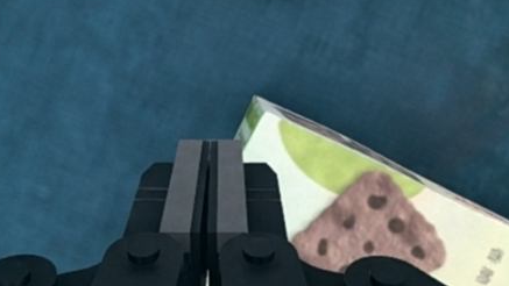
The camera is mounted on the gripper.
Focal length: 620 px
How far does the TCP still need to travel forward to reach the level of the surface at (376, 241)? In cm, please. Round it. about 7 cm
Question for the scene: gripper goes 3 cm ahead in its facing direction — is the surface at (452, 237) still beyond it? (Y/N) Y
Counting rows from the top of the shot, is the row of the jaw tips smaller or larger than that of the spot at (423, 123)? larger
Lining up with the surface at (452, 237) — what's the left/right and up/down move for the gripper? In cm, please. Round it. right: 8 cm, then down: 6 cm
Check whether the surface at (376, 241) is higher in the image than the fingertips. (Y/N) N
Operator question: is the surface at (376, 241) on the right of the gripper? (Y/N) Y
